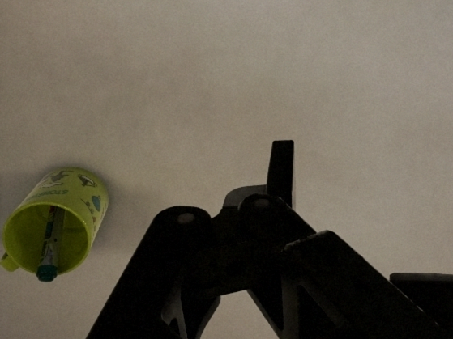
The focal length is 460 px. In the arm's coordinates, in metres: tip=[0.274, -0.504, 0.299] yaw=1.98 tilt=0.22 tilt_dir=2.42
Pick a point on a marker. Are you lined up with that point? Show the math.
Marker: at (49, 264)
Spot straight below the gripper: (265, 35)
Error right in the picture ≈ -0.242 m
Error up in the picture ≈ -0.204 m
Picture right, in the arm's axes = (cos(yaw), sin(yaw)) = (cos(1.98), sin(1.98)) = (-0.398, 0.917)
Picture up, in the arm's axes = (-sin(yaw), cos(yaw)) = (-0.917, -0.398)
Move = error right · picture right + error up · picture up = -0.242 · (-0.398, 0.917) + (-0.204) · (-0.917, -0.398) = (0.283, -0.141) m
Target = tip + move = (0.274, -0.504) + (0.283, -0.141) = (0.557, -0.645) m
Distance to move = √(0.283² + (-0.141)²) = 0.316 m
Lined up (within 0.02 m)? 0.316 ≥ 0.02, so no
